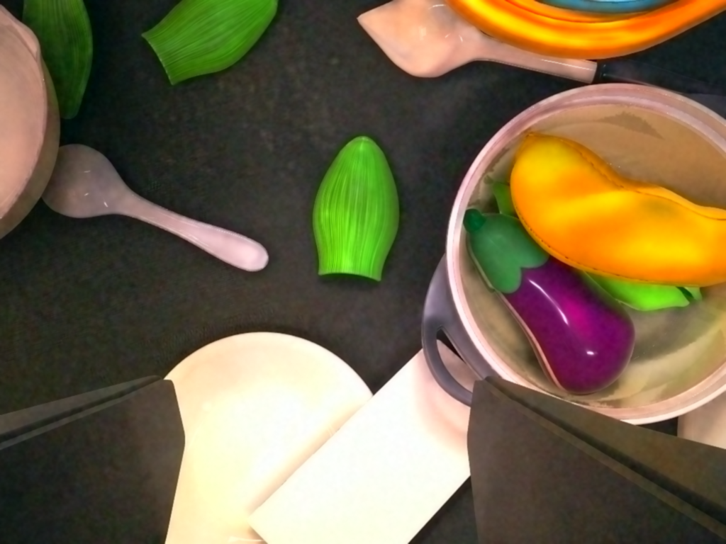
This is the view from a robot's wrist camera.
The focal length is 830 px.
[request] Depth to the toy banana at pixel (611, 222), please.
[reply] 266 millimeters
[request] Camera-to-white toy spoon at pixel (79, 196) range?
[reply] 332 millimeters
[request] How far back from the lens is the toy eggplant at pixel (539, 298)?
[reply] 294 millimeters
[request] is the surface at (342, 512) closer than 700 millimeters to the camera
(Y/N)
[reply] Y
